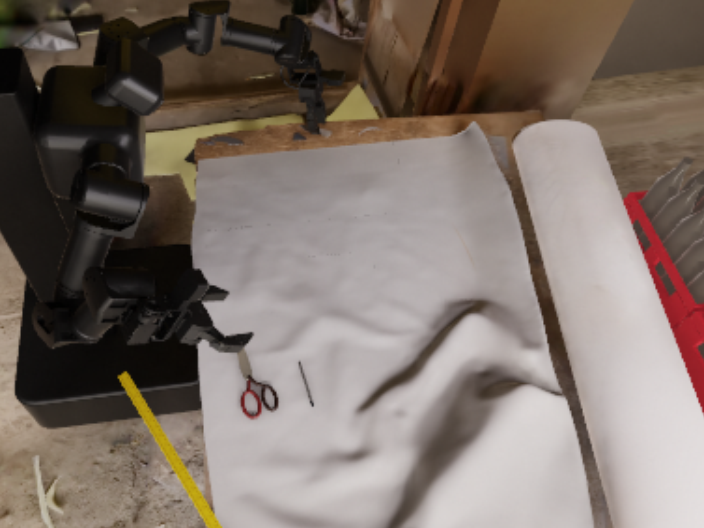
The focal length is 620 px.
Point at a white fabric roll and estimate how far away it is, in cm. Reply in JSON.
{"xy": [609, 329], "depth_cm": 151.9}
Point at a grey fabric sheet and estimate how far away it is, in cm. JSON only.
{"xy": [393, 500], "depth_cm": 141.2}
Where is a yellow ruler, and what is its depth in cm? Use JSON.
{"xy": [133, 394], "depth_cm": 153.5}
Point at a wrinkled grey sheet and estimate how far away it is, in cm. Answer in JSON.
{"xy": [406, 262], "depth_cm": 179.0}
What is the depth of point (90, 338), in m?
1.296
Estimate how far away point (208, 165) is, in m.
1.958
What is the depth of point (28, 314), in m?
2.094
